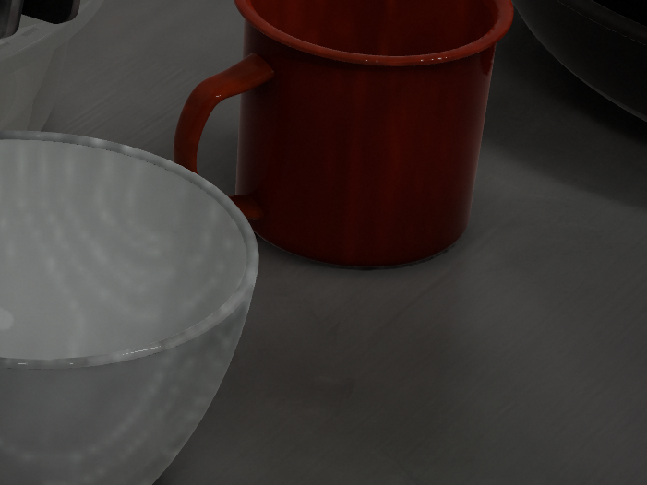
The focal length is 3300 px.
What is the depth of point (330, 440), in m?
0.987
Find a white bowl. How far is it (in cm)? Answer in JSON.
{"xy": [43, 381], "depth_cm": 87.6}
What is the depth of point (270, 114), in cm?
106.4
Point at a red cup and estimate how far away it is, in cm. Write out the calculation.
Location: (388, 37)
Endpoints: (221, 71), (483, 129)
Apparent size = sqrt((483 - 221)**2 + (129 - 71)**2) = 268 px
Physical size ~ 8.9 cm
Depth = focal length * physical size / apparent size = 3300 * 8.9 / 268 = 109.6 cm
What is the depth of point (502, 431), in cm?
99.6
